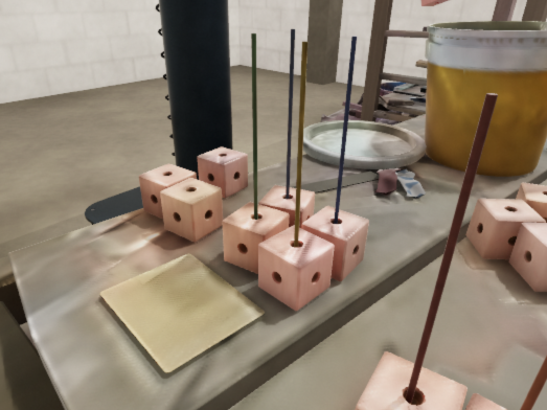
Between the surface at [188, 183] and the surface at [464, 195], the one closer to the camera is the surface at [464, 195].
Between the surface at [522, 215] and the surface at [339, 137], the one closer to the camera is the surface at [522, 215].
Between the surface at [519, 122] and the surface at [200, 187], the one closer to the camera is the surface at [200, 187].
